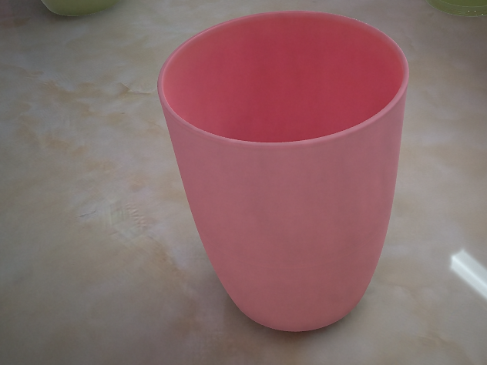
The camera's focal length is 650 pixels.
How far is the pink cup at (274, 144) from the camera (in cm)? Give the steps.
Physical size ≈ 11.4 cm
Endpoints: (253, 320), (291, 10)
Apparent size = √((291 − 253)² + (320 − 10)²) = 312 px
Distance from the camera = focal length × physical size / apparent size = 650 × 11.4 / 312 = 23.8 cm
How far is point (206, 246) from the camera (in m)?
0.228
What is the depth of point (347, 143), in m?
0.179
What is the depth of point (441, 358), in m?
0.238
